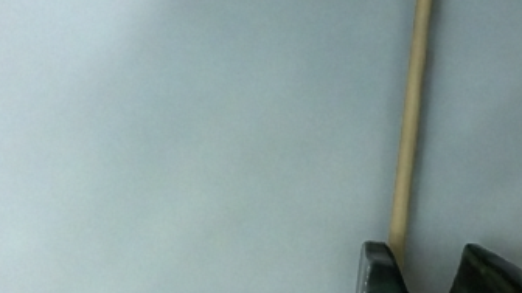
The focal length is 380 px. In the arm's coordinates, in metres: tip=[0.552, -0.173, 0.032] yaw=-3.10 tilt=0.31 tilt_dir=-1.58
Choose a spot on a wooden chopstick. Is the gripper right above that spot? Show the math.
Wooden chopstick: pixel (401, 199)
Where the gripper would land: (404, 256)
Offset right in the image ≈ -0.005 m
Offset up in the image ≈ 0.020 m
Image right, in the arm's axes = (cos(yaw), sin(yaw)) = (cos(-3.10), sin(-3.10)) = (-0.999, -0.042)
Image up, in the arm's axes = (-sin(yaw), cos(yaw)) = (0.042, -0.999)
Move = offset right × image right + offset up × image up = -0.005 × (-0.999, -0.042) + 0.020 × (0.042, -0.999) = (0.006, -0.020) m
Goal = tip + move = (0.552, -0.173) + (0.006, -0.020) = (0.558, -0.193) m
Distance to move = √(0.006² + (-0.020)²) = 0.021 m
Lined up (within 0.02 m)? 0.021 ≥ 0.02, so no
